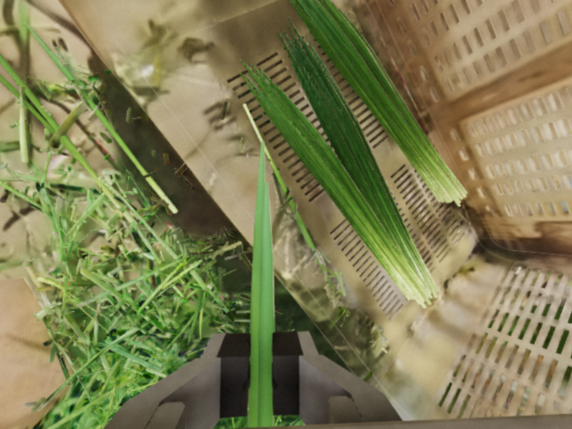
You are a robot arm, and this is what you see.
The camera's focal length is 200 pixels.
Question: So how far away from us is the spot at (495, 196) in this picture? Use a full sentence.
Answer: The distance between the lens and the spot at (495, 196) is 14.0in.

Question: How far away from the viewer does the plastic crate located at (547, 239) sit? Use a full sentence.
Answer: Measured from the camera, the plastic crate located at (547, 239) is 13.4in away.

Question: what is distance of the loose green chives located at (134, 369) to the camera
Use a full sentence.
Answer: The loose green chives located at (134, 369) has a depth from the camera of 9.9in.

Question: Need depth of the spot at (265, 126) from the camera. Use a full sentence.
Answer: The distance from the camera to the spot at (265, 126) is 10.4in.

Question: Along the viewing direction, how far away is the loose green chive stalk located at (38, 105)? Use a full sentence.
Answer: The z-distance from the camera to the loose green chive stalk located at (38, 105) is 8.4in.

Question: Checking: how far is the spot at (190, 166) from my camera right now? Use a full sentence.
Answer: The spot at (190, 166) has a depth from the camera of 9.2in.

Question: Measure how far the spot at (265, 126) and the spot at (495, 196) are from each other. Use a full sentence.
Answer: The distance of the spot at (265, 126) from the spot at (495, 196) is about 15.6in.

